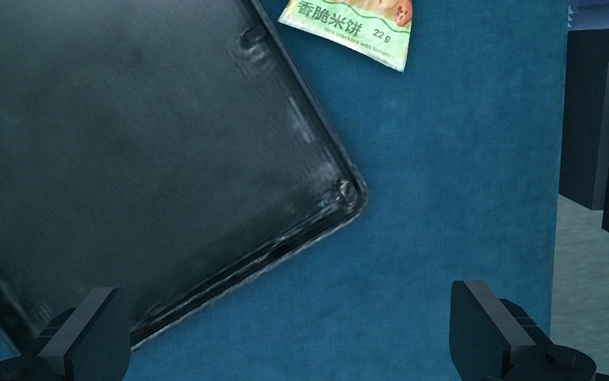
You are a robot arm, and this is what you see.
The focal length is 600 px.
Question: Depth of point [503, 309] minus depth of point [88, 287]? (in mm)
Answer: -328

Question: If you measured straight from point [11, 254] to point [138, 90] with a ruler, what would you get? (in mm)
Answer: 158

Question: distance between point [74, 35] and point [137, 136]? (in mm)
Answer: 81

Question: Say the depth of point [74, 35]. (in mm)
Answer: 415

